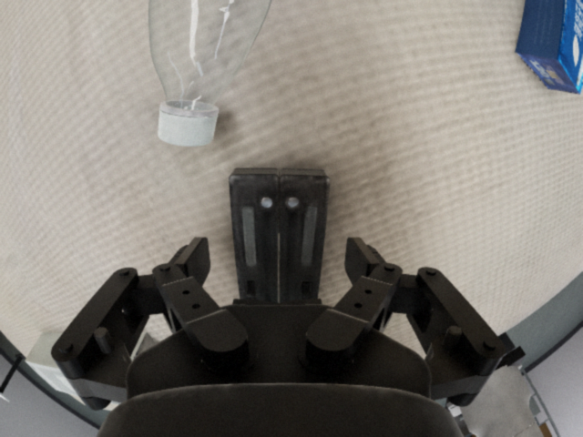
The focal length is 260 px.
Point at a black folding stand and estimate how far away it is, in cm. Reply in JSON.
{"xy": [265, 257], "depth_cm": 17.5}
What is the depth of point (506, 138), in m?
0.156
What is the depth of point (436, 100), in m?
0.145
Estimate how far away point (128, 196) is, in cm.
16.9
